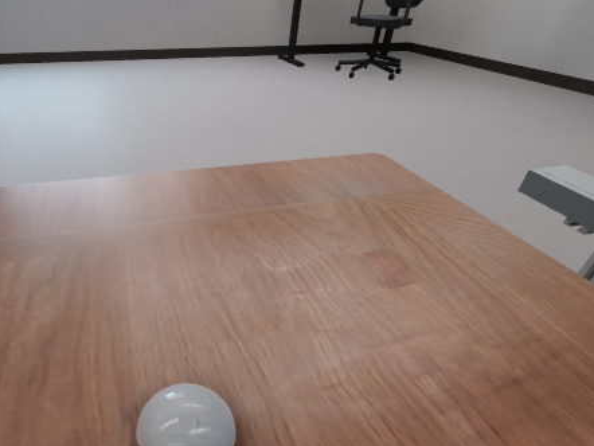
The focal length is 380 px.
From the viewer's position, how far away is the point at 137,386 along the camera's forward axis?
0.146m

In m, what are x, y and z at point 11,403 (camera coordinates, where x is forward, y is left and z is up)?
(0.127, 0.116, -0.074)

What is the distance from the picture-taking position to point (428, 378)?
0.592 ft

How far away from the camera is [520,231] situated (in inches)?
68.30

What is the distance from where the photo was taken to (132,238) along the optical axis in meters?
0.242

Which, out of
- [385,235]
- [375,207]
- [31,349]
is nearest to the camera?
[31,349]

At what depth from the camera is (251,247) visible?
252mm

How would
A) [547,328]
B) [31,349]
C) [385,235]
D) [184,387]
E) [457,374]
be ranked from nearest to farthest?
[184,387] < [31,349] < [457,374] < [547,328] < [385,235]

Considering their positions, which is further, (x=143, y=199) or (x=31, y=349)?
(x=143, y=199)

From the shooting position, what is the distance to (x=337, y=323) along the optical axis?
20.2 centimetres

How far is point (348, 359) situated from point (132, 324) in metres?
0.107

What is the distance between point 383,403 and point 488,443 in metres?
0.038

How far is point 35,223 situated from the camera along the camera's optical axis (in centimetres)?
24.2

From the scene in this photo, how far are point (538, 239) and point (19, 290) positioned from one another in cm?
182.4

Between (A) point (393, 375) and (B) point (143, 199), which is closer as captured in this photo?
(A) point (393, 375)

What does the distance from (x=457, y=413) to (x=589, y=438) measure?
0.155 ft

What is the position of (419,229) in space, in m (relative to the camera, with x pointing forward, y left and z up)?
(0.302, -0.082, -0.008)

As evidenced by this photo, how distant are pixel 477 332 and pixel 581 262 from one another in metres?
1.618

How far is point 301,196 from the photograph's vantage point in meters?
0.327

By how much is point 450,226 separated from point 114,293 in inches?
9.42

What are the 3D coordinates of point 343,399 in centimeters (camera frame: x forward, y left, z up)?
(16.2, -1.8, -7.6)

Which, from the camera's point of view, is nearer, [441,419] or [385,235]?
[441,419]

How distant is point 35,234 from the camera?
23.1cm
